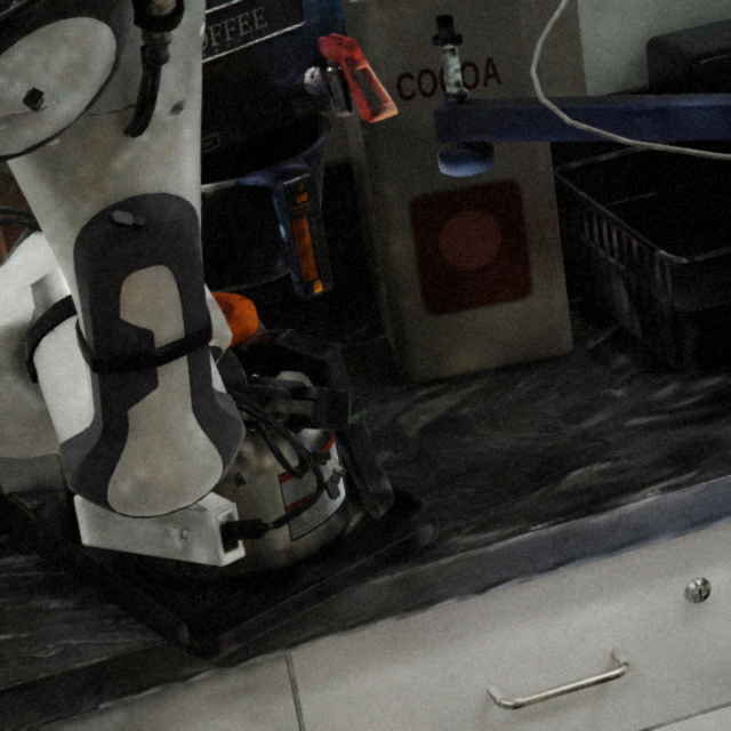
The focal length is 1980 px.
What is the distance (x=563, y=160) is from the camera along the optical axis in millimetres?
2004

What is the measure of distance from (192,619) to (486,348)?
43.4 cm

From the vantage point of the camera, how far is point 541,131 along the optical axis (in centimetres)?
107.8

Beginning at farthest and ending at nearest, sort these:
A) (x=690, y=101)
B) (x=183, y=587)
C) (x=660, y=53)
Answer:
(x=660, y=53) > (x=183, y=587) > (x=690, y=101)

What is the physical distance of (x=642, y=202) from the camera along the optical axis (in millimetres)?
1867

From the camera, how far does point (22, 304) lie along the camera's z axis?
3.579 ft

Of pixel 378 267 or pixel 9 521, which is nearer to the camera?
pixel 9 521

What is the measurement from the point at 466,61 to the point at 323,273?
1.344 ft

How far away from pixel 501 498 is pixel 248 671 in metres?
0.233

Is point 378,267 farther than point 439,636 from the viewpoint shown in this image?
Yes

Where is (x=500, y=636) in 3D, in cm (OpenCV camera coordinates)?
(10.1, 20.3, 147.9)

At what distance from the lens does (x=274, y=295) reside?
75.99 inches

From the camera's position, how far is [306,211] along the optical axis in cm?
121.9

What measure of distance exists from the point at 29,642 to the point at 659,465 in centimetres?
48.9

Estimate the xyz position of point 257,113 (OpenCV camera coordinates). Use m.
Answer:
(-0.070, -0.164, 1.286)

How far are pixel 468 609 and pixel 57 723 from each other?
12.18 inches

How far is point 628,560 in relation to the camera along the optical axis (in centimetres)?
148.8

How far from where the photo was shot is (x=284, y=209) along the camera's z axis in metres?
1.212

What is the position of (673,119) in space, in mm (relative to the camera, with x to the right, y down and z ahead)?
(163, -130, 1048)

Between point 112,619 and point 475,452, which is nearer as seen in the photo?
point 112,619

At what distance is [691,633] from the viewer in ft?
5.023

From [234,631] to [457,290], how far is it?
1.415ft

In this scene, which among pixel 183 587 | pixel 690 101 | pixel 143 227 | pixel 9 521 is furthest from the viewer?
pixel 9 521
